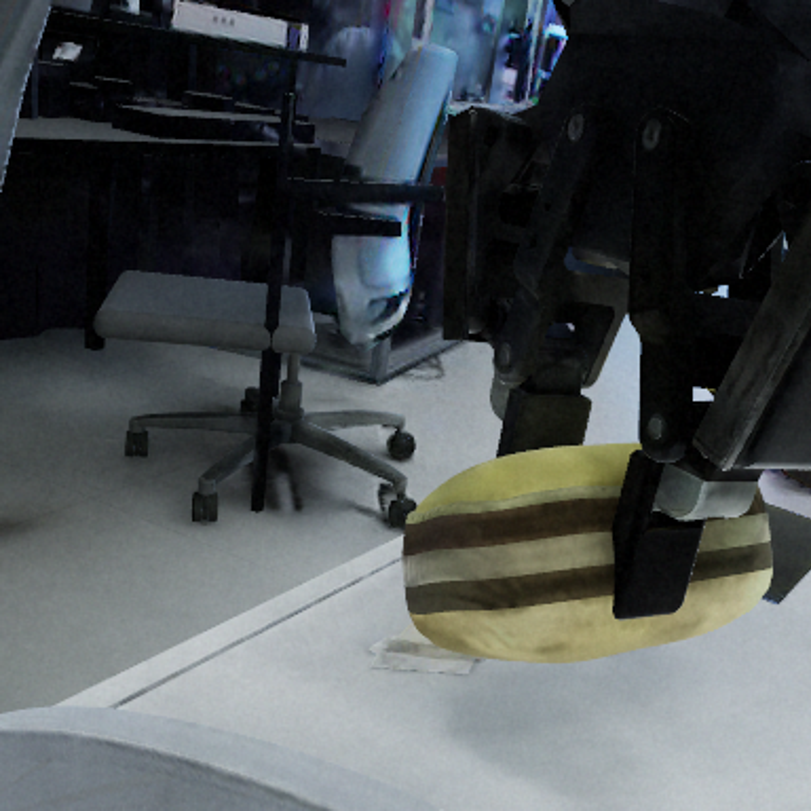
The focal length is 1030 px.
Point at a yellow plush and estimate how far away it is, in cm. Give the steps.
Position in the image: (474, 575)
Opposite edges: (574, 445), (598, 658)
Size in the image = sqrt((598 - 574)^2 + (658 - 445)^2) = 214 px
Actual size ≈ 4.6 cm
Depth = focal length * actual size / size in the image = 1030 * 4.6 / 214 = 22.1 cm
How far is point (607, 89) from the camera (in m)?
0.226
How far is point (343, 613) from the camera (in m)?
0.294
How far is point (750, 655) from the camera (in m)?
0.310
